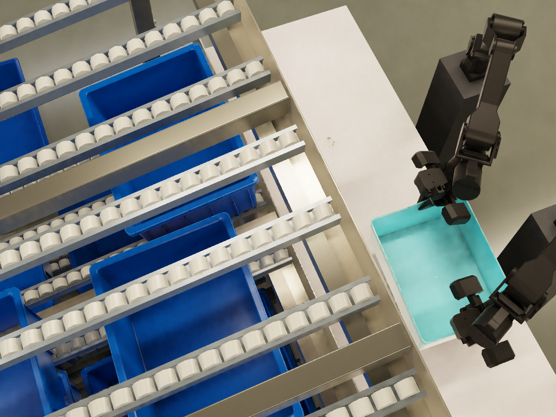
From the lens, point (x=360, y=37) is about 209 centimeters away.
Measured from the camera, point (x=526, y=95) is 281 centimeters away.
From the lens, point (x=426, y=201) is about 168 centimeters away.
The distance from the camera to point (x=188, y=408) is 153 centimeters.
